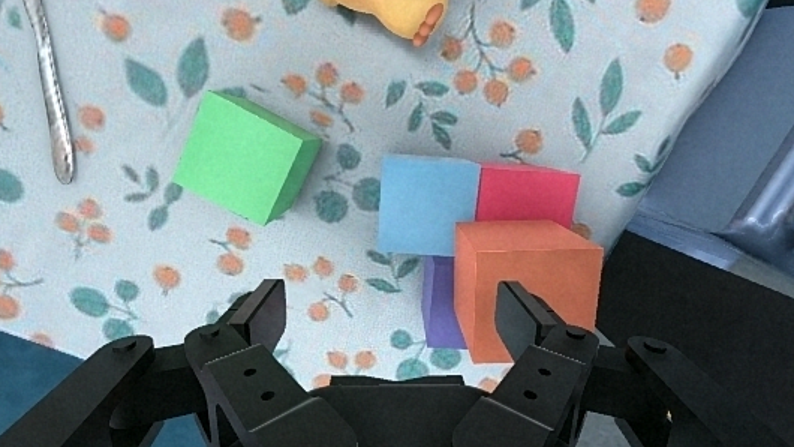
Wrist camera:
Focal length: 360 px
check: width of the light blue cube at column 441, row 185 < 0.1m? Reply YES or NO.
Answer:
YES
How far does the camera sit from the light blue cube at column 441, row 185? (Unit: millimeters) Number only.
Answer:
255
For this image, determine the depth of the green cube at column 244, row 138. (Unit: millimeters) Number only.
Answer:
245
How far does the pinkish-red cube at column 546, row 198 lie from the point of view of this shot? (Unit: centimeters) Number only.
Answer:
25.7
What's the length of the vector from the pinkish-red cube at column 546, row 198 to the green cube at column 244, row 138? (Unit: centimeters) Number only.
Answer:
21.7
